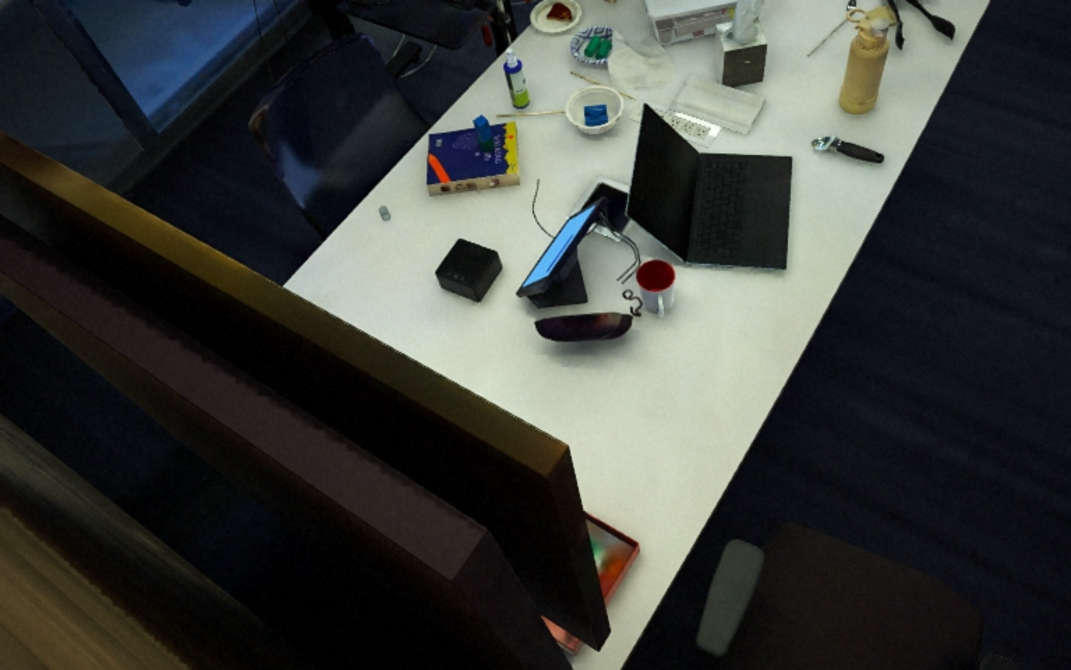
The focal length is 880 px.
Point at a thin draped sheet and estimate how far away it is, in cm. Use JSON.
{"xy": [636, 63], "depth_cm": 242.8}
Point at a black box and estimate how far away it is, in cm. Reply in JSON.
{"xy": [463, 263], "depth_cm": 211.0}
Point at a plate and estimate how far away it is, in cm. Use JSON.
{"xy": [544, 6], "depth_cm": 262.8}
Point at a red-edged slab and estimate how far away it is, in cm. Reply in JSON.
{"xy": [611, 593], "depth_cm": 170.8}
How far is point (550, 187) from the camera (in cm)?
228.1
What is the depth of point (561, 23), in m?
2.590
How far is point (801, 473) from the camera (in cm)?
256.7
